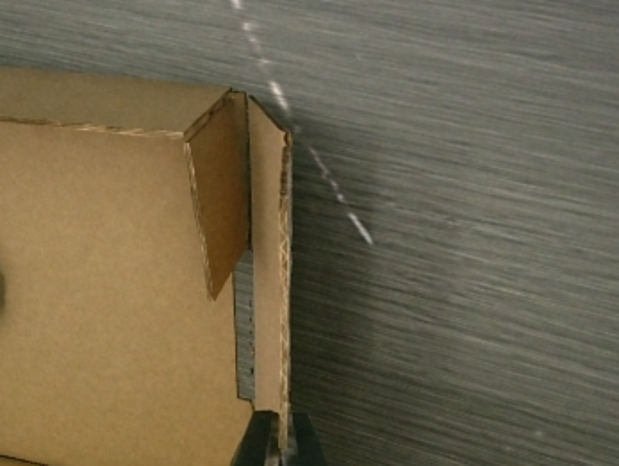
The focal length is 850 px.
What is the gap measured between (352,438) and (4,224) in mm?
115

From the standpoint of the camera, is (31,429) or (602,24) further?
(31,429)

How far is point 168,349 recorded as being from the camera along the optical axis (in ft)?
0.790

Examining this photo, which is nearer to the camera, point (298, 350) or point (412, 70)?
point (412, 70)

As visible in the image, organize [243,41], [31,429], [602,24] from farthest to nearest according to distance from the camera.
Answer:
[31,429]
[243,41]
[602,24]

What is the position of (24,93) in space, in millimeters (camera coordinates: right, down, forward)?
(-67, -33, 201)

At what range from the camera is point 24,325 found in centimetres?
25.3

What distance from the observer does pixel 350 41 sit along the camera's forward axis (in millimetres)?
192

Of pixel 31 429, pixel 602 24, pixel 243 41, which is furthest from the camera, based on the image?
pixel 31 429

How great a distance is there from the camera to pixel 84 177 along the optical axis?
0.226 m

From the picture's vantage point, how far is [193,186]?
184mm

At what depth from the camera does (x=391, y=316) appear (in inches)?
8.52

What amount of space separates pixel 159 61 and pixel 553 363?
0.120m

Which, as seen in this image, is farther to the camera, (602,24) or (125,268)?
(125,268)

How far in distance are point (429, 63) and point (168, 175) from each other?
0.072m

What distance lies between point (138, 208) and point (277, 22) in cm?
6.3

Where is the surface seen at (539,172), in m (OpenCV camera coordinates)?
(0.051, -0.013, 0.190)

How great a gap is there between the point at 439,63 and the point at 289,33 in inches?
1.37

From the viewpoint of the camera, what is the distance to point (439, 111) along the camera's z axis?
0.628 ft

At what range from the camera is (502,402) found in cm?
21.6

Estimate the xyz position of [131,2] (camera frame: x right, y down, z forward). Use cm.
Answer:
(-4.3, -5.5, 20.5)

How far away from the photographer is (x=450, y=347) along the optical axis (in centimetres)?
21.4
